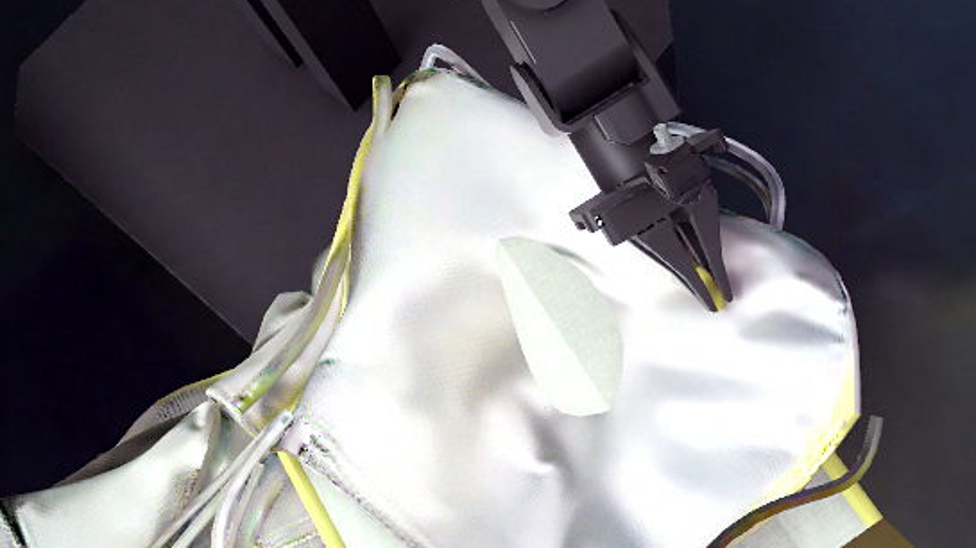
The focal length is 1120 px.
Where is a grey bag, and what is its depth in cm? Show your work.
Location: (557, 346)
Endpoints: (539, 241), (594, 413)
Apparent span = sqrt((594 - 539)^2 + (413 - 241)^2) = 181 px
Real span ≈ 12.7 cm
Distance from the camera = focal length * real span / apparent span = 1120 * 12.7 / 181 = 78.6 cm
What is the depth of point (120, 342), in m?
1.452
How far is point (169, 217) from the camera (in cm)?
123.5
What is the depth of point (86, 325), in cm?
146.7
